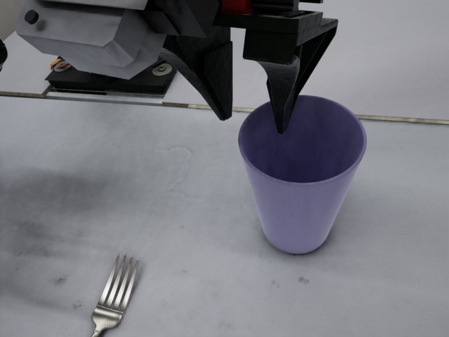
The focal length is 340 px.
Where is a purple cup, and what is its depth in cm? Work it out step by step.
Location: (326, 160)
Opposite edges: (262, 229), (321, 97)
Size in pixels = sqrt((321 - 262)^2 + (229 - 97)^2) = 145 px
True size: about 11.8 cm
Distance = focal length * true size / size in pixels = 340 * 11.8 / 145 = 27.7 cm
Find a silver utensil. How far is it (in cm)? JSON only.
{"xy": [110, 318], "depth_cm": 29.1}
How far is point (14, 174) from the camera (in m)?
0.42
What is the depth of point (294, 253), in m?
0.31
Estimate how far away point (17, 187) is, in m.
0.41
